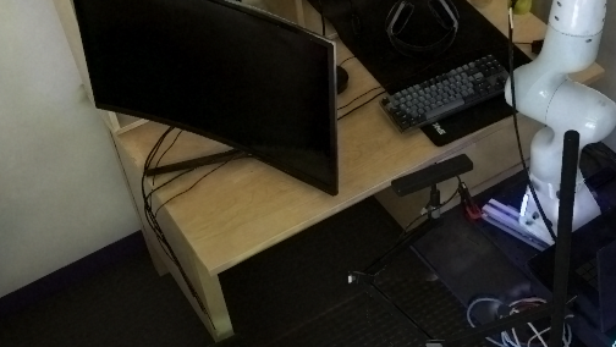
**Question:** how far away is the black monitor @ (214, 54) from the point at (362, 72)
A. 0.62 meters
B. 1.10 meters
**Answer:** A.

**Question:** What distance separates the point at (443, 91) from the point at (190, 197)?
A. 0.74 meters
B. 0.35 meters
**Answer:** A.

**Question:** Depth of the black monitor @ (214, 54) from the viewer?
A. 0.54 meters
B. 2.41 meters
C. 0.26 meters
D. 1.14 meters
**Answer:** B.

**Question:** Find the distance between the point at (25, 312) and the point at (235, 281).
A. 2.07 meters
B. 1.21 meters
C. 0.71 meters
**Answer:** C.

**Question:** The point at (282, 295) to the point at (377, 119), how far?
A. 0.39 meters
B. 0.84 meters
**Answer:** B.

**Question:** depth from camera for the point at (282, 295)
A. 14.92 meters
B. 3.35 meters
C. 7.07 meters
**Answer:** B.

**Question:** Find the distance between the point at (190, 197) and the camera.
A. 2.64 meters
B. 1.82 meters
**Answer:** A.

